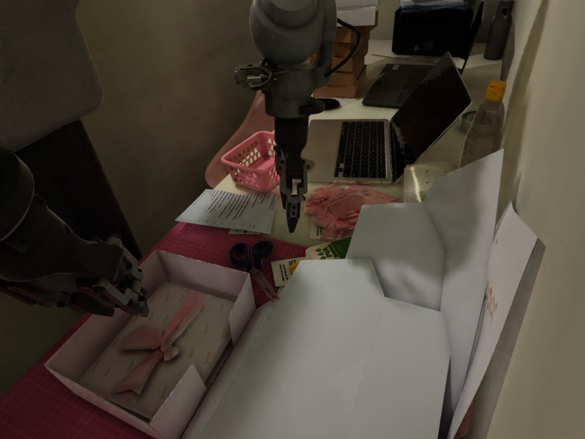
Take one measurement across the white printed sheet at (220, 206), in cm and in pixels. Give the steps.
True span ≈ 17.8 cm
Opposite edges: (192, 203), (274, 214)
Span in pixels = sqrt((274 - 192)^2 + (214 - 203)^2) = 83 px
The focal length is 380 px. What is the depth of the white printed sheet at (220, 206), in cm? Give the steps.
Depth = focal length * true span / span in pixels = 380 * 17.8 / 83 = 81.5 cm
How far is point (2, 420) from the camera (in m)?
0.476
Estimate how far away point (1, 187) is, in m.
0.196
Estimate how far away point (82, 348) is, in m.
0.493
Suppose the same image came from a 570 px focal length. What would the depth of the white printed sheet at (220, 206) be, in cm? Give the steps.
Depth = focal length * true span / span in pixels = 570 * 17.8 / 83 = 122.2 cm
